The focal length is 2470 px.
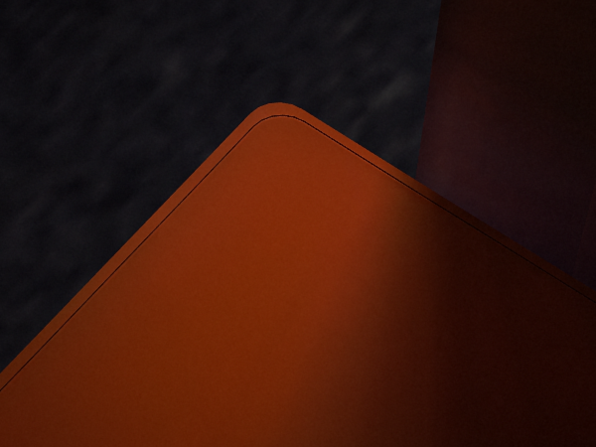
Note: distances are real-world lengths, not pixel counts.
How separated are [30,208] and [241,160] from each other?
2.727 feet

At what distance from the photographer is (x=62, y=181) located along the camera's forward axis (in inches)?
55.92

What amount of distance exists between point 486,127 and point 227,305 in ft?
0.313

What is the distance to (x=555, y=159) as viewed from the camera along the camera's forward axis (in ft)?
2.014

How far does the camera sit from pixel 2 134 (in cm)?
143.7

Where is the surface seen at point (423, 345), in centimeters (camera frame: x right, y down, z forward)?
(2.9, 2.8, 56.3)

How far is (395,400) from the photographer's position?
55.5cm

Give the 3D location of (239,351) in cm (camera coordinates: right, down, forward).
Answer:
(-1.3, 2.9, 56.0)

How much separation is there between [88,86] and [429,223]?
0.895 metres

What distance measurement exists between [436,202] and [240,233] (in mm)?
47

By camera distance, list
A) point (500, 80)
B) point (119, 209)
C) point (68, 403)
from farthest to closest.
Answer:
1. point (119, 209)
2. point (500, 80)
3. point (68, 403)

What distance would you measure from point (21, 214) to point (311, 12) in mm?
226

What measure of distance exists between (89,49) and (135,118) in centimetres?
5.9

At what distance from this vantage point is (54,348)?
1.833 ft

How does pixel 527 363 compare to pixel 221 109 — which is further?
pixel 221 109

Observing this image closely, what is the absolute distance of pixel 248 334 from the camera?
56.3 centimetres

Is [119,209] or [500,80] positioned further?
[119,209]

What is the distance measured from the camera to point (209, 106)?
145.5cm

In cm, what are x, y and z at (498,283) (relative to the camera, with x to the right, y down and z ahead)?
(4.6, 1.4, 57.3)

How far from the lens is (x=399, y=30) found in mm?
1494

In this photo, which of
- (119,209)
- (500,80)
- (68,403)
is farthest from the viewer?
(119,209)

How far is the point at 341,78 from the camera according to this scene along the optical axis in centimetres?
147.1

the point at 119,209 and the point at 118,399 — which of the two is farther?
the point at 119,209
